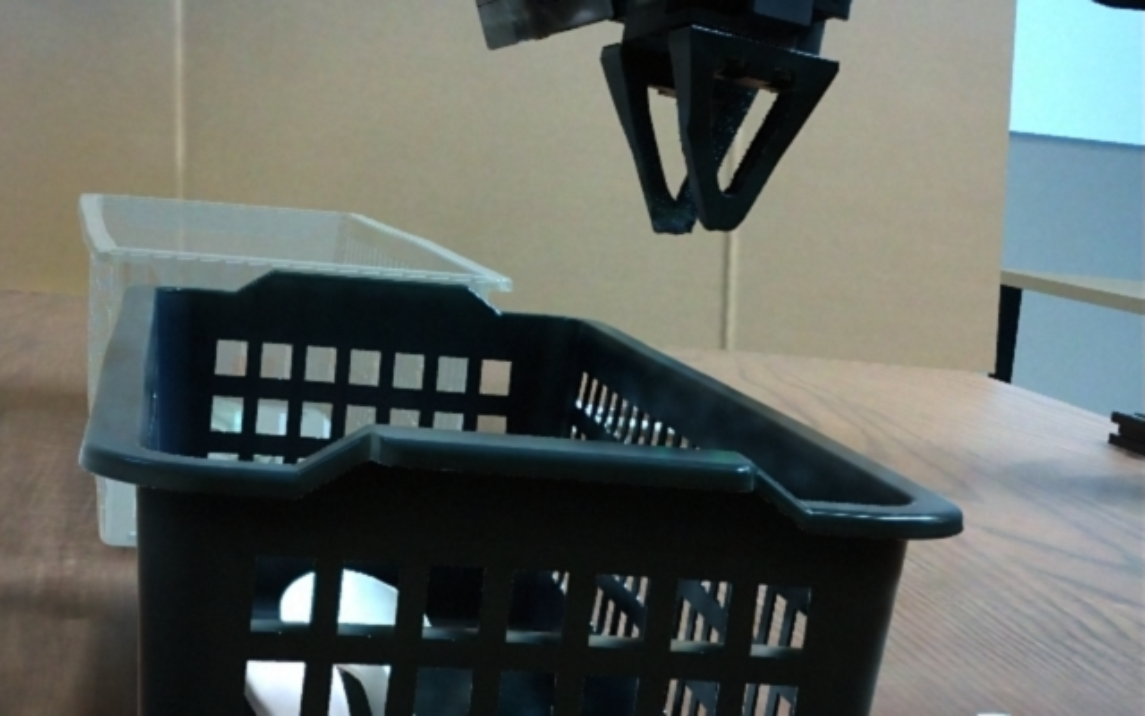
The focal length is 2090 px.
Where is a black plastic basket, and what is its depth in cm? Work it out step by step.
Pixel: (761, 480)
Opposite edges: (135, 492), (932, 492)
Apparent size = 932 - 135 = 797 px
Actual size ≈ 12.0 cm
Depth = focal length · actual size / apparent size = 2090 · 12.0 / 797 = 31.5 cm
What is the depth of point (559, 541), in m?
0.29
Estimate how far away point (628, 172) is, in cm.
145.6
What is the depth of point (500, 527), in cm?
29.2
